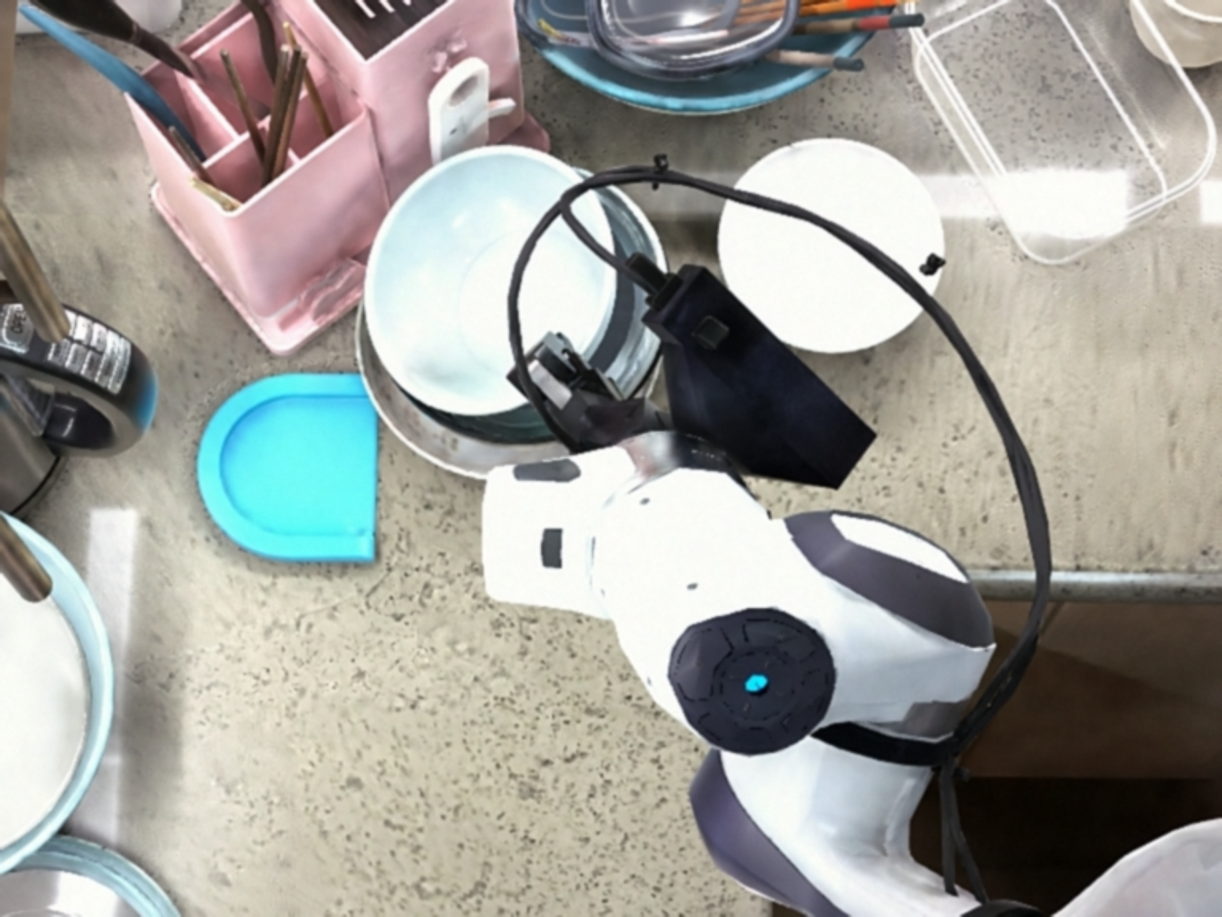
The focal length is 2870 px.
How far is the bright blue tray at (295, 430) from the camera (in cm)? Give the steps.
Actual span ~ 11.1 cm
Edge pixels: (287, 374), (287, 561)
Span in the image = 561 - 374 = 187 px
Distance from the camera = focal length * actual span / span in the image = 2870 * 11.1 / 187 = 170.4 cm
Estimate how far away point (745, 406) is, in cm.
137.0
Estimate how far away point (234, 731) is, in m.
1.614
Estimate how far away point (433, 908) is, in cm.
158.6
